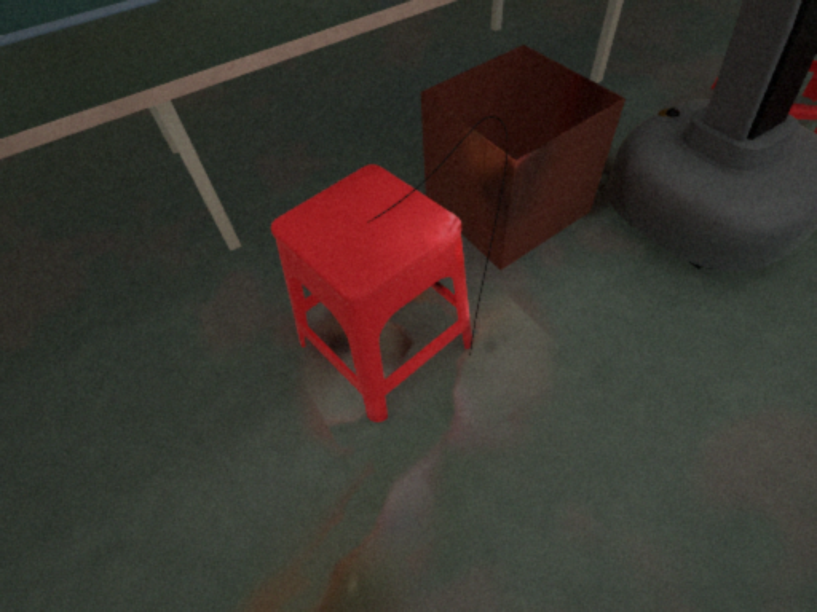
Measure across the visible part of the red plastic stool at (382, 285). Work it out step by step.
Physical size ~ 47.7 cm
Edge pixels: (308, 199), (439, 350)
Apparent size = sqrt((439 - 308)**2 + (350 - 199)**2) = 200 px
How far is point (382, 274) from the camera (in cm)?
90.2
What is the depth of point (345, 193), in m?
1.055
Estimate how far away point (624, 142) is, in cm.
145.3
